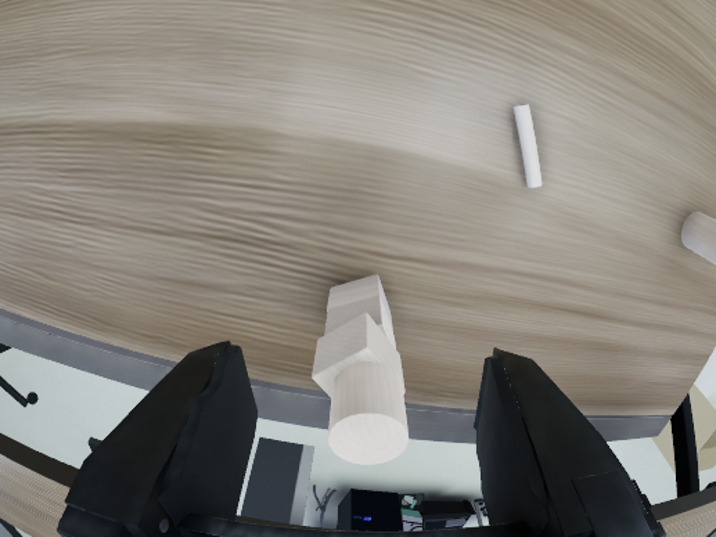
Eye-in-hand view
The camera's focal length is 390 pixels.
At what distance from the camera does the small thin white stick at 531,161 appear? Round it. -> Roughly 19 cm from the viewpoint.
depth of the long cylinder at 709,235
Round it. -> 19 cm from the camera.
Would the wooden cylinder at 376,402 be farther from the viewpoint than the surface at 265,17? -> no
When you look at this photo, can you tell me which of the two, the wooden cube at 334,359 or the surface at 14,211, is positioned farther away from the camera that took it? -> The surface at 14,211 is the more distant one.
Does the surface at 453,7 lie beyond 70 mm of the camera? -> yes
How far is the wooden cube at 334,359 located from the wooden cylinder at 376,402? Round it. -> Around 3 cm.
